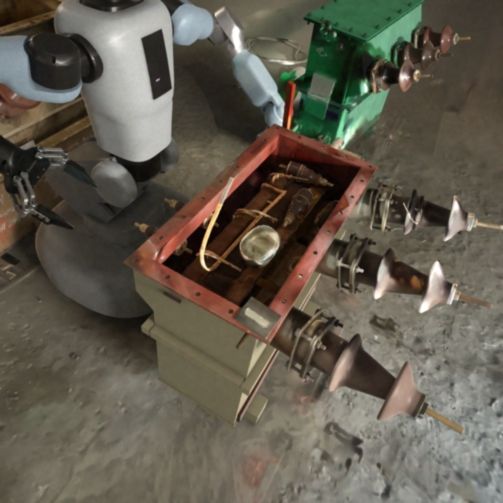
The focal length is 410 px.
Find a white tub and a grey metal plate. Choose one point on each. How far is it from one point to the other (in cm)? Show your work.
White tub: at (253, 245), depth ~ 105.9 cm
Grey metal plate: at (264, 316), depth ~ 81.9 cm
Offset in the image plane ~ 14.4 cm
Depth offset = 105.9 - 81.9 = 24.0 cm
Straight-line distance = sqrt(offset in the image plane**2 + depth offset**2) = sqrt(14.4**2 + 24.0**2) = 28.0 cm
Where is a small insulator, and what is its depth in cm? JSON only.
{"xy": [301, 202], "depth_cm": 113.7}
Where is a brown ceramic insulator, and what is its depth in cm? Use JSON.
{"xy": [308, 173], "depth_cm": 124.7}
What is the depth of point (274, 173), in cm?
124.9
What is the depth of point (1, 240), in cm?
156.5
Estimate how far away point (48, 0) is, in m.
1.45
